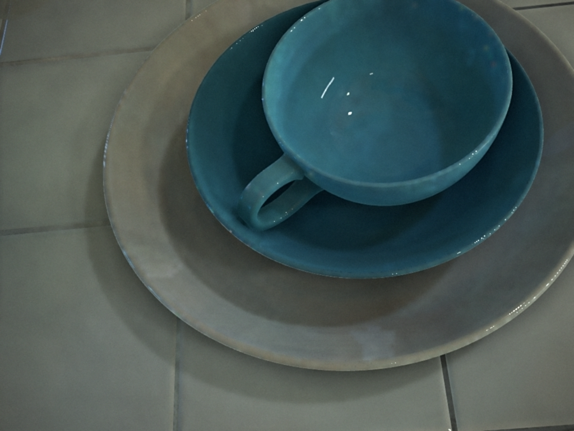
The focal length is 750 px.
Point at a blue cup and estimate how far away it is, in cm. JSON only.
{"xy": [425, 80], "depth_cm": 35.1}
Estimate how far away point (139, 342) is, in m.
0.33
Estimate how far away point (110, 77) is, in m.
0.41
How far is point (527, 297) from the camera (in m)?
0.28
